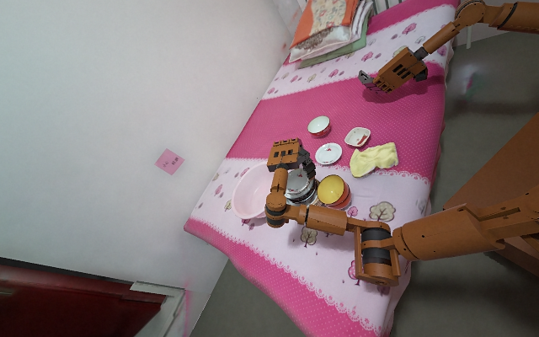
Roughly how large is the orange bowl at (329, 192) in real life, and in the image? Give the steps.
Physical size: about 13.1 cm
Edges: (320, 202), (343, 179)
Apparent size = sqrt((343 - 320)^2 + (202 - 179)^2) = 33 px
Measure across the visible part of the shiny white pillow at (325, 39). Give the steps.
Physical size: about 49.2 cm
Edges: (290, 52), (351, 30)
Apparent size = sqrt((351 - 290)^2 + (52 - 30)^2) = 65 px
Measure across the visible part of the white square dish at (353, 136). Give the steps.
Physical size: about 9.8 cm
Edges: (352, 145), (362, 127)
Apparent size = sqrt((362 - 352)^2 + (145 - 127)^2) = 21 px
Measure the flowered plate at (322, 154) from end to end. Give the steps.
Physical size: about 13.3 cm
Edges: (316, 153), (341, 153)
Apparent size = 341 - 316 = 25 px
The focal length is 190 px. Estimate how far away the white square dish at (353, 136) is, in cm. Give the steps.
Depth = focal length * physical size / apparent size = 190 * 9.8 / 21 = 88.7 cm
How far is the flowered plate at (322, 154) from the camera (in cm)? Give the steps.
Depth = focal length * physical size / apparent size = 190 * 13.3 / 25 = 101.1 cm
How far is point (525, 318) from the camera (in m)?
0.72
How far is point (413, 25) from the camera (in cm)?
115.5
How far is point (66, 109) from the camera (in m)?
0.98
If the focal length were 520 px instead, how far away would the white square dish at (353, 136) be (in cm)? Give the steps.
Depth = focal length * physical size / apparent size = 520 * 9.8 / 21 = 242.7 cm
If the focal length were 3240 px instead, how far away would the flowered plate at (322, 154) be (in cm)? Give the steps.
Depth = focal length * physical size / apparent size = 3240 * 13.3 / 25 = 1723.7 cm
